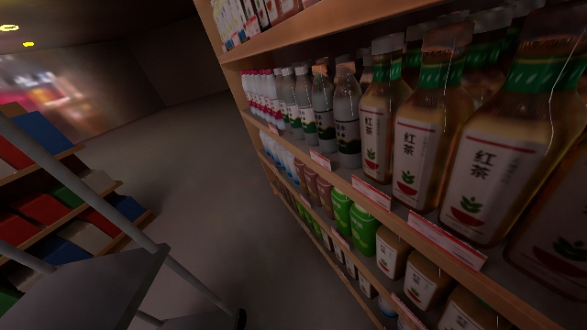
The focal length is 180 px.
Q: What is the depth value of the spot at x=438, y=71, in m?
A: 0.194m.
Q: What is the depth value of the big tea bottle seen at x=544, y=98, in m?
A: 0.144m.
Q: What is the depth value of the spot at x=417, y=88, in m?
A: 0.221m.
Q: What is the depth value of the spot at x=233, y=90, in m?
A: 1.123m.
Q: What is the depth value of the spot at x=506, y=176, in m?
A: 0.174m.
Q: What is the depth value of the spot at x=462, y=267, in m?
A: 0.227m.
